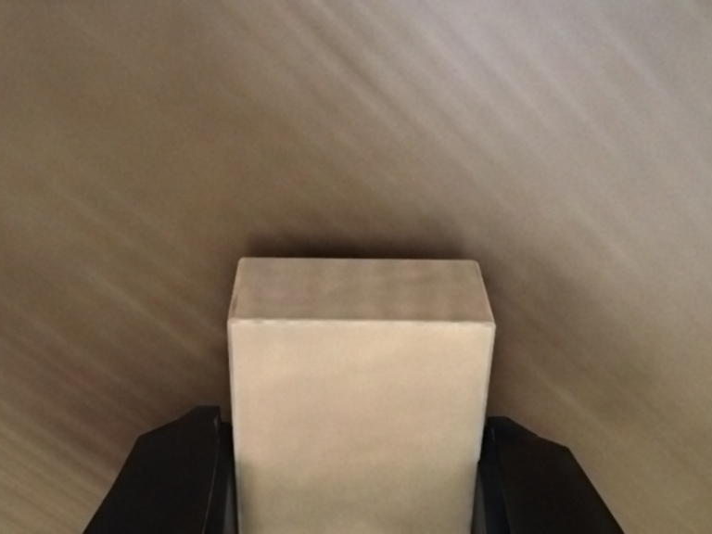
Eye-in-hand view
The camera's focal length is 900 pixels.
From the viewpoint of this photo, the wooden block @ [327, 428] is 10.6cm away.
The range from the camera to point [461, 44] is 10.5cm.
The depth of point [433, 518] is 11.3cm.
Measured point to point, the wooden block @ [327, 428] and point [546, 101] are 4.7cm apart.
From where the picture was taken, point [200, 511] is about 9.9cm away.
